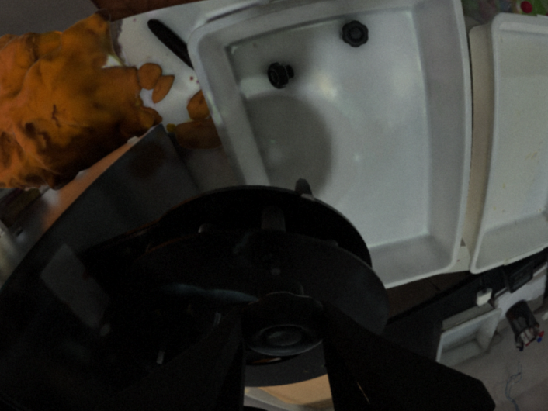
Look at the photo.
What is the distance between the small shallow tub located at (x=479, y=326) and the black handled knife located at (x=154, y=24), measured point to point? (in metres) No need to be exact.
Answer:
1.10
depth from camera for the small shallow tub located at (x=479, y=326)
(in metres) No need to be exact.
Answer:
0.69
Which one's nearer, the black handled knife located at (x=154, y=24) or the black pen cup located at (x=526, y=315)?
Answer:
black handled knife
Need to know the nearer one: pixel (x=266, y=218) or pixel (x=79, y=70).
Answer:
pixel (x=266, y=218)
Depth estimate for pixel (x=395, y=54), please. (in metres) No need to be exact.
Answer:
0.32
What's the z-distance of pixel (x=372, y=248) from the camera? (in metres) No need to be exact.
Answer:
0.50
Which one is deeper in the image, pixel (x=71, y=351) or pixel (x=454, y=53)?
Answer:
pixel (x=454, y=53)
